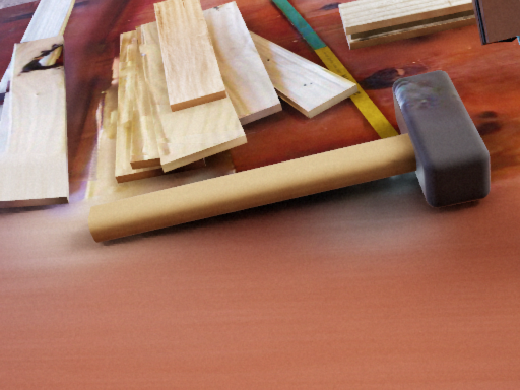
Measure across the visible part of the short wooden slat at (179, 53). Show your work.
Actual span ~ 4.5 cm
Edges: (162, 58), (212, 45)
Span in pixels = sqrt((212 - 162)**2 + (58 - 45)**2) = 52 px
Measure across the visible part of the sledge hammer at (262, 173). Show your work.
Actual span ~ 25.9 cm
Edges: (90, 208), (478, 131)
Span in pixels = sqrt((478 - 90)**2 + (208 - 131)**2) = 396 px
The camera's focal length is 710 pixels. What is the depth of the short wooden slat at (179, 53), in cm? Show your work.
Distance from the camera = focal length * actual span / span in pixels = 710 * 4.5 / 52 = 61.4 cm
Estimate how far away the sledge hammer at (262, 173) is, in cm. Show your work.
Distance from the camera = focal length * actual span / span in pixels = 710 * 25.9 / 396 = 46.4 cm
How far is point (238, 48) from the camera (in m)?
0.638
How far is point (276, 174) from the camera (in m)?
0.469
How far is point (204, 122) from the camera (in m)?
0.543
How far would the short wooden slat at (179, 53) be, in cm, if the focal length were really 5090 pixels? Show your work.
Distance from the camera = focal length * actual span / span in pixels = 5090 * 4.5 / 52 = 440.5 cm
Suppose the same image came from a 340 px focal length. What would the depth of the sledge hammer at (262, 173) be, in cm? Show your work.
Distance from the camera = focal length * actual span / span in pixels = 340 * 25.9 / 396 = 22.2 cm
